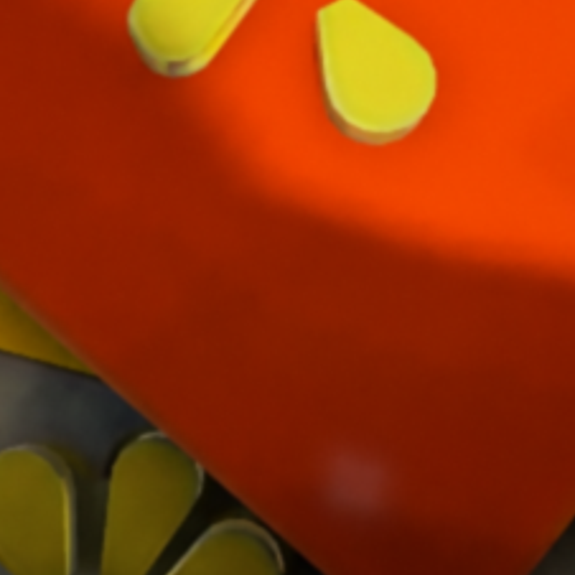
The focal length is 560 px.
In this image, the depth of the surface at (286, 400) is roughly 6.8cm.
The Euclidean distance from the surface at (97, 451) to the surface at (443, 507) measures 4.7cm.
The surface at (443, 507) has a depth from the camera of 6.8cm.
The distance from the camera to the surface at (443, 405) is 6.9cm.
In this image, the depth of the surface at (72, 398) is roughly 8.1cm.
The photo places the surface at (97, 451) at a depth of 8.0cm.
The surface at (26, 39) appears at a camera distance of 7.2cm.
